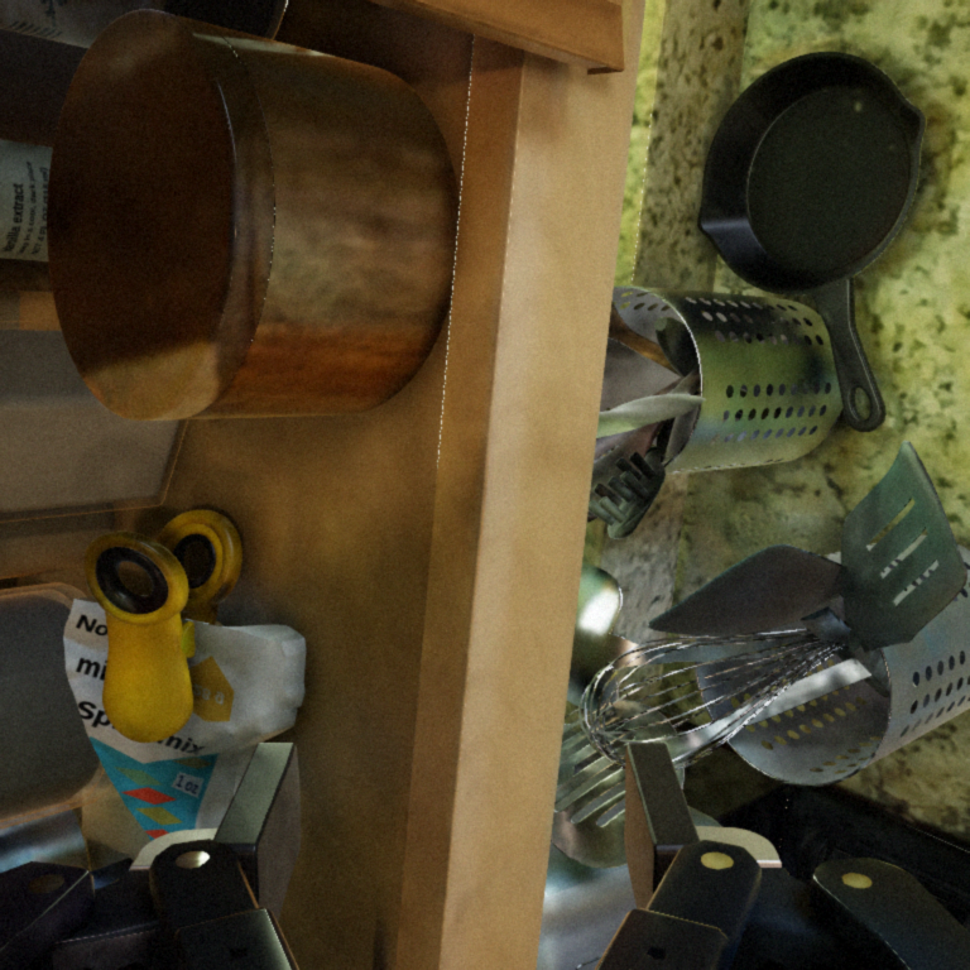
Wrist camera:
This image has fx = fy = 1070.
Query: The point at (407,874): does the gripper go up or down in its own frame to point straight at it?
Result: In the gripper frame, the vertical direction toward the point at (407,874) is down.
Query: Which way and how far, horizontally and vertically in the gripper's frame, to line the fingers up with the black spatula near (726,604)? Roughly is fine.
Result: To line the gripper up with the black spatula near (726,604) in its own frame, it should move 12 cm right and 6 cm down.
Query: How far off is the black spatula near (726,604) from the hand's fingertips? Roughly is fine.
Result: About 33 cm from the black spatula near (726,604).
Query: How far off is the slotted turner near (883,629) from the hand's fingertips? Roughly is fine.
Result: About 36 cm from the slotted turner near (883,629).
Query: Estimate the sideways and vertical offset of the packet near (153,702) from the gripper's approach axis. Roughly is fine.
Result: Aligning the claw with the packet near (153,702) in the tool frame takes 10 cm left and 4 cm down.
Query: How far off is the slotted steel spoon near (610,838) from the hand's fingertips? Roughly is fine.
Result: About 43 cm from the slotted steel spoon near (610,838).
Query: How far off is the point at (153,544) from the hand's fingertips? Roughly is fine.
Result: About 15 cm from the point at (153,544).
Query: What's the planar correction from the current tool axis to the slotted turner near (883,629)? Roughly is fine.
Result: The sideways and vertical offset from the gripper's axis to the slotted turner near (883,629) is 19 cm right and 7 cm down.
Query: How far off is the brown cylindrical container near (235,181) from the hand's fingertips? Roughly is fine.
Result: About 13 cm from the brown cylindrical container near (235,181).
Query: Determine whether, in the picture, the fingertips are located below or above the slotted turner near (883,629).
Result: The fingertips appear below the slotted turner near (883,629) in the picture.
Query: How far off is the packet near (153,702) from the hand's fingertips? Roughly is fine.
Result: About 17 cm from the packet near (153,702).
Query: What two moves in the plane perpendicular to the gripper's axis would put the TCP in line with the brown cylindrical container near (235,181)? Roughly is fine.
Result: The alignment correction needed for the brown cylindrical container near (235,181) in the gripper's frame is 5 cm left and 11 cm up.
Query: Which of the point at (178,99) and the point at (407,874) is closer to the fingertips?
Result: closer: the point at (407,874)
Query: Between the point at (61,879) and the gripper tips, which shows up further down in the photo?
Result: In the photo, the point at (61,879) appears further down.
